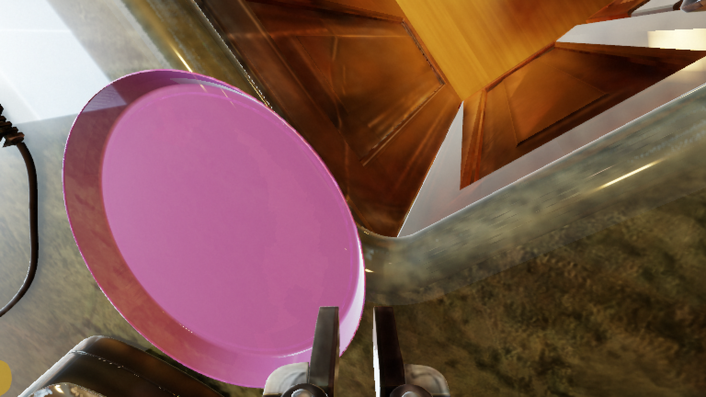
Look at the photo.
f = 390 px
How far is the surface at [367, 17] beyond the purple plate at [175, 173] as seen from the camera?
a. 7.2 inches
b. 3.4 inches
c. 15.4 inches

c. 15.4 inches

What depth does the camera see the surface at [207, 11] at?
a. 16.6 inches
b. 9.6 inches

b. 9.6 inches

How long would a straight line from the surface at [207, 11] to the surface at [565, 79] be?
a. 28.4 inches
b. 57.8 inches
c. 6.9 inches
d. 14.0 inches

d. 14.0 inches

